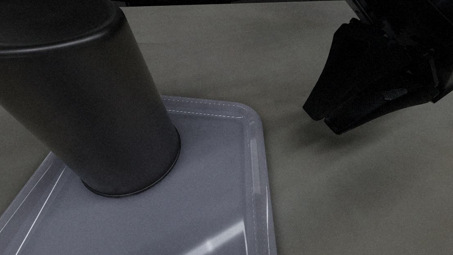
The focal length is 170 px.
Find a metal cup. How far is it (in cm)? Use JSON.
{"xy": [81, 70], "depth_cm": 6.8}
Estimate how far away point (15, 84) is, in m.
0.062
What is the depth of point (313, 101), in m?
0.153
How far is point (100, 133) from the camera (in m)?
0.090
